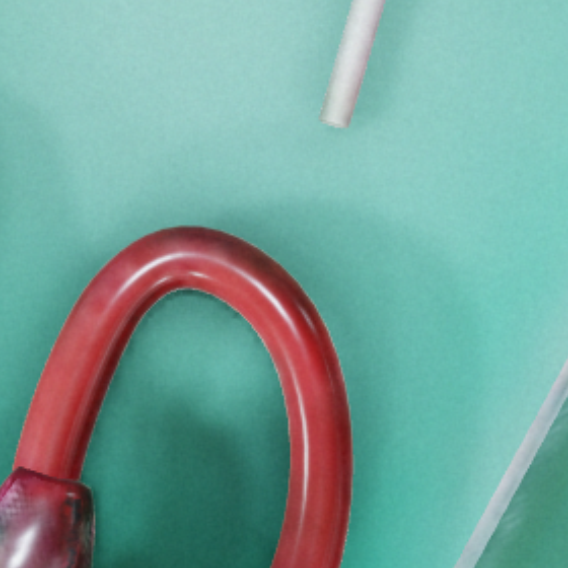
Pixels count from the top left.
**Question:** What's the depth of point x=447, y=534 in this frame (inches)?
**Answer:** 8.1

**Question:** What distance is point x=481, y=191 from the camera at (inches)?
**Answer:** 8.1

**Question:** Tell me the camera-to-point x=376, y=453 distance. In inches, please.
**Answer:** 8.1

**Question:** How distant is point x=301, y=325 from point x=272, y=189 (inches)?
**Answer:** 0.9

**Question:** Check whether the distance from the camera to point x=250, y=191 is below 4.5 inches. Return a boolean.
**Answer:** false

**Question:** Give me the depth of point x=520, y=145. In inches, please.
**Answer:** 8.1

